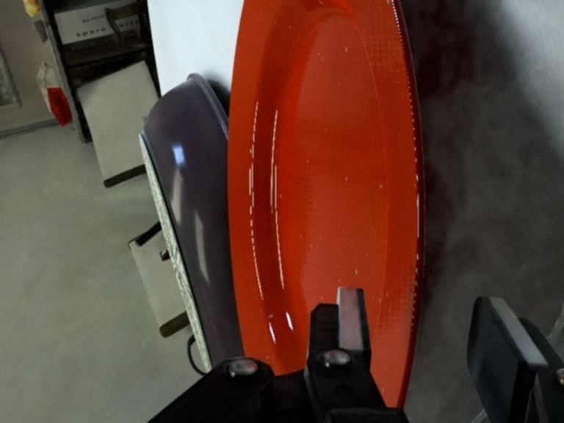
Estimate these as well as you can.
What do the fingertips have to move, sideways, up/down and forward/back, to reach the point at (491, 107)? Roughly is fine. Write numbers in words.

two centimetres to the right / five centimetres up / three centimetres forward

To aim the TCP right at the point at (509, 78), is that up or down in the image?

up

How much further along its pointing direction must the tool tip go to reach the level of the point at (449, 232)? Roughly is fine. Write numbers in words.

six centimetres

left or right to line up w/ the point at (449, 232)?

right

